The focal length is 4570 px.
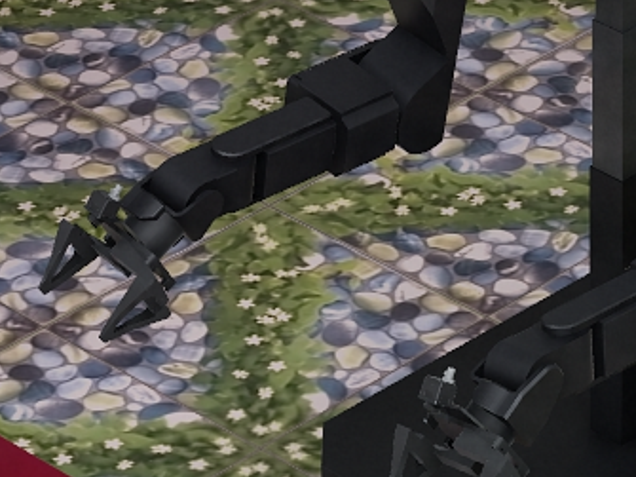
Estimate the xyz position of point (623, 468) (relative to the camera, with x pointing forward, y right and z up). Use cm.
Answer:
(514.6, 34.5, -25.9)

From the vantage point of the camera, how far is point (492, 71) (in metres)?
6.396

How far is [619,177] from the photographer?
5.001 meters

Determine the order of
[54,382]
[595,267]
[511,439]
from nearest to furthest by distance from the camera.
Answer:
[511,439] < [595,267] < [54,382]

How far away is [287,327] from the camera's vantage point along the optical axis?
5.859m

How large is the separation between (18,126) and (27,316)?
0.485 m

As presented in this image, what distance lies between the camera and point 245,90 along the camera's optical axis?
6375mm

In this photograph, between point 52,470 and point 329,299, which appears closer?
point 52,470

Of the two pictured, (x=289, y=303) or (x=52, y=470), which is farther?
(x=289, y=303)

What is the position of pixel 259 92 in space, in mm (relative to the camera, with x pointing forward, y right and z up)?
(6369, -82, 204)

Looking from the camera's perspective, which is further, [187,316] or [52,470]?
[187,316]

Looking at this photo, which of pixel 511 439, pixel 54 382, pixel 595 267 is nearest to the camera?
pixel 511 439

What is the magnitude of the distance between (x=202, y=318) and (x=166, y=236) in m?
1.059

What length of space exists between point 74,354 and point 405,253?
0.477 metres

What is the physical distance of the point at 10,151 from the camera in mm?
6257

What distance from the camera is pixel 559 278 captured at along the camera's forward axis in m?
5.936

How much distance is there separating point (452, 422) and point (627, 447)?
716mm

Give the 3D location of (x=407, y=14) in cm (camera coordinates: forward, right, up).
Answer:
(499.0, 9.7, 24.5)

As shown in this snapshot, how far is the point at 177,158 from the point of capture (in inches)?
191.30

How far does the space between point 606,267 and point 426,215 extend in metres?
1.020

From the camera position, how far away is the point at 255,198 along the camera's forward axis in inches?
193.46

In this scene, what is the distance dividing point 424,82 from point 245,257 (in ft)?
3.482

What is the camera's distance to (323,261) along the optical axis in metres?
5.991
